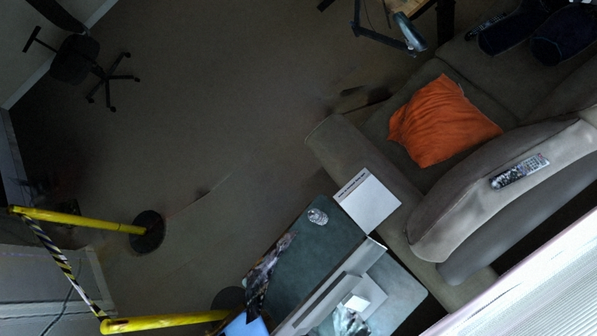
Out of the book at 373,202 and the remote at 532,165, closest to the camera is the remote.
The width of the orange pillow at 442,107 is 0.38 m.
The flat screen at 319,304 appears at a camera distance of 1.31 m.
The width of the book at 373,202 is 0.23 m.
